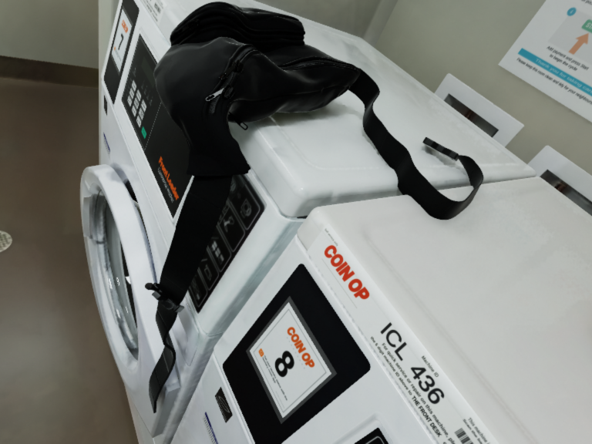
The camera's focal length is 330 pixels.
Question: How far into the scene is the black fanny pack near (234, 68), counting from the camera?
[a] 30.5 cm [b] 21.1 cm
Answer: a

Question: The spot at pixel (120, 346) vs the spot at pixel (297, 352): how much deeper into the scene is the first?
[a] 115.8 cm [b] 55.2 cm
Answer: b

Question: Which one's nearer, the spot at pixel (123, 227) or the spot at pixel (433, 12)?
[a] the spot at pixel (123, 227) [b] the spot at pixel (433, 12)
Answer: a

